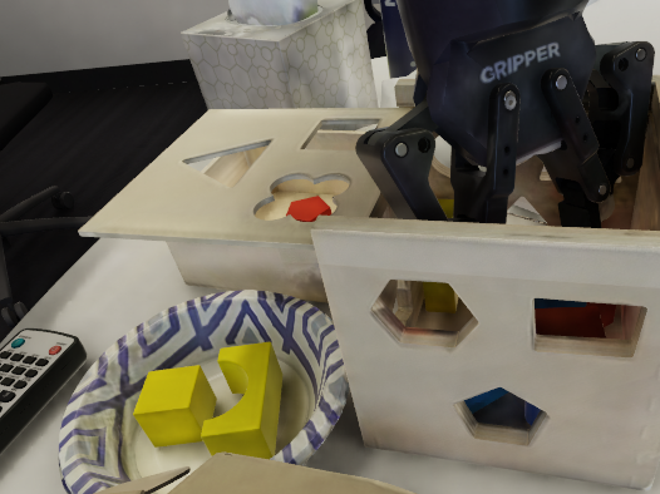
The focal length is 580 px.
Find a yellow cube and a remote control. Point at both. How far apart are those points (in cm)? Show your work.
Yellow cube: pixel (185, 391), depth ≈ 30.9 cm
Remote control: pixel (3, 408), depth ≈ 33.2 cm
Difference across the image ≈ 11.3 cm
Depth difference = 33.2 − 30.9 = 2.3 cm
Distance = √(difference across the image² + depth difference²) = √(11.3² + 2.3²) = 11.5 cm
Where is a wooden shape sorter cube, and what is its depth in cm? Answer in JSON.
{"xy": [404, 352], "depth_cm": 24.9}
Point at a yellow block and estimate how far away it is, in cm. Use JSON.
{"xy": [252, 416], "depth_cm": 29.0}
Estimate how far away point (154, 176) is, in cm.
29.3
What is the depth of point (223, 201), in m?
0.265
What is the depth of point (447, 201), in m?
0.345
